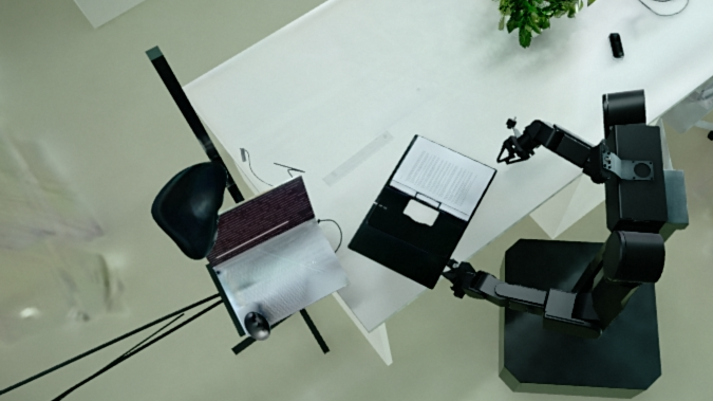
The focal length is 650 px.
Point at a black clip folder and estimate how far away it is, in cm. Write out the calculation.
Position in the image: (450, 195)
Endpoints: (382, 187), (464, 232)
Size in pixels = √((464 − 382)² + (232 − 187)²) = 94 px
Actual size ≈ 32.7 cm
Distance = focal length × actual size ÷ size in pixels = 650 × 32.7 ÷ 94 = 226.1 cm
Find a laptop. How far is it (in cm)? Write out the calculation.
Position in the image: (269, 262)
Endpoints: (245, 200), (300, 309)
Size in pixels = √((300 − 245)² + (309 − 200)²) = 122 px
Actual size ≈ 37.6 cm
Distance = focal length × actual size ÷ size in pixels = 650 × 37.6 ÷ 122 = 200.3 cm
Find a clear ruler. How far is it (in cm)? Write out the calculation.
Position in the image: (368, 148)
Endpoints: (326, 182), (390, 134)
Size in pixels = √((390 − 326)² + (182 − 134)²) = 80 px
Actual size ≈ 29.6 cm
Distance = focal length × actual size ÷ size in pixels = 650 × 29.6 ÷ 80 = 240.5 cm
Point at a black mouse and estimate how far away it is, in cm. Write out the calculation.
Position in the image: (259, 330)
Endpoints: (246, 315), (268, 337)
Size in pixels = √((268 − 246)² + (337 − 315)²) = 31 px
Actual size ≈ 9.4 cm
Distance = focal length × actual size ÷ size in pixels = 650 × 9.4 ÷ 31 = 197.1 cm
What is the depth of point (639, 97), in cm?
162.7
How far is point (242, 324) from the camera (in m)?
1.954
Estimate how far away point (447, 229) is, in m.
2.196
